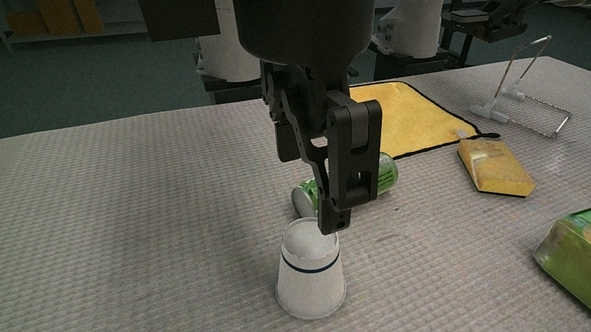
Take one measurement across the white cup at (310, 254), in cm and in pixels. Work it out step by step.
Real size ≈ 10.0 cm
Endpoints: (310, 217), (310, 320)
Apparent size = 320 - 217 = 103 px
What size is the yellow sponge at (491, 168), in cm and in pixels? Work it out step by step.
Real size ≈ 11.9 cm
Endpoints: (468, 139), (513, 197)
Apparent size = sqrt((513 - 468)^2 + (197 - 139)^2) = 73 px
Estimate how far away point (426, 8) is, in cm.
81.4
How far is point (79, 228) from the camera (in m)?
0.394
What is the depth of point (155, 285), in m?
0.338
